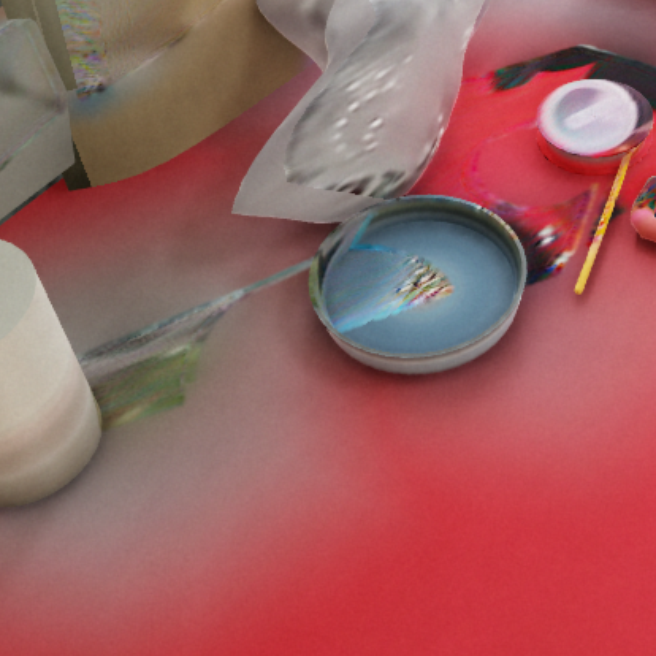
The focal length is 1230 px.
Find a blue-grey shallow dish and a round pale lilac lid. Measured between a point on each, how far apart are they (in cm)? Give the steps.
Blue-grey shallow dish: at (403, 273), depth ≈ 85.2 cm
Round pale lilac lid: at (599, 118), depth ≈ 93.6 cm
Difference across the image ≈ 18.4 cm
Depth difference = 93.6 - 85.2 = 8.4 cm
Straight-line distance = sqrt(difference across the image^2 + depth difference^2) = sqrt(18.4^2 + 8.4^2) = 20.2 cm
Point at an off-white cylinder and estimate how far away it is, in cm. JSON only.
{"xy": [8, 368], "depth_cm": 67.5}
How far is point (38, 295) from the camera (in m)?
0.69
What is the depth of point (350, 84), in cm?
87.3
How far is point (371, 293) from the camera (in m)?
0.84
